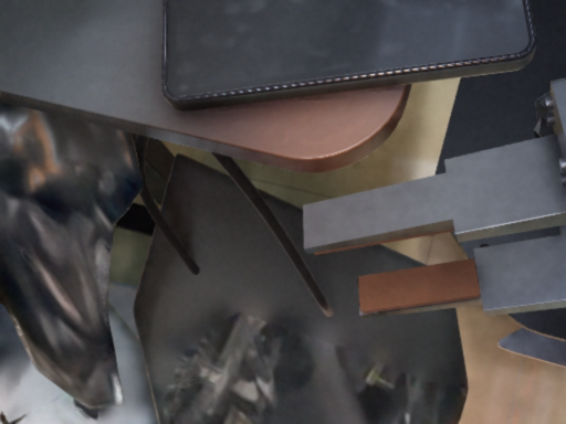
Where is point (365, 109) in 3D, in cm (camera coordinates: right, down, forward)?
(3.7, -4.6, 29.9)

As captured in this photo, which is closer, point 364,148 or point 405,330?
point 364,148

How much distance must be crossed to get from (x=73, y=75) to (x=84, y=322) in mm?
176

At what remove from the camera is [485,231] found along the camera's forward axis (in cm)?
19.1

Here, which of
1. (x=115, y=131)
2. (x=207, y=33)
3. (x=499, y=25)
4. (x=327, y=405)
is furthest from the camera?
(x=327, y=405)

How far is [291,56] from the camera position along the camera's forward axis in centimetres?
30.0

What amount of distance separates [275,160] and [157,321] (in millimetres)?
282

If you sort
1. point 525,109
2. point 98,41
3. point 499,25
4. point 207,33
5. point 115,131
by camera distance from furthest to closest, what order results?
point 525,109, point 115,131, point 98,41, point 207,33, point 499,25

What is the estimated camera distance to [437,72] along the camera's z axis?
28.8 cm

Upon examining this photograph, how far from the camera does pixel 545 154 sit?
0.628ft

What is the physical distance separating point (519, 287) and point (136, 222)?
3.003 feet

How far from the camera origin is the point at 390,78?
29.1 centimetres

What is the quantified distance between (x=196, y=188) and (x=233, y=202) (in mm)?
33

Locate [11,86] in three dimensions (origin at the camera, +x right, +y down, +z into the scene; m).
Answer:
(-0.137, -0.063, 0.335)

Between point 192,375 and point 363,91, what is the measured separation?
34.6 centimetres

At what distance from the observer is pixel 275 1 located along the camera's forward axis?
31.0 centimetres

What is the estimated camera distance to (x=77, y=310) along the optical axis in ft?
1.406

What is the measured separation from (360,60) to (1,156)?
0.684 feet

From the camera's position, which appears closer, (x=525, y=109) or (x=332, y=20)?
(x=332, y=20)

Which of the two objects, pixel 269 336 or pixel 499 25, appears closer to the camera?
pixel 499 25

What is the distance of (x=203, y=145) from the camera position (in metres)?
0.318

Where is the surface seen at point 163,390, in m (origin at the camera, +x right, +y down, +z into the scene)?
(-0.101, 0.150, 0.559)

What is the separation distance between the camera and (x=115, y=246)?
1126 millimetres
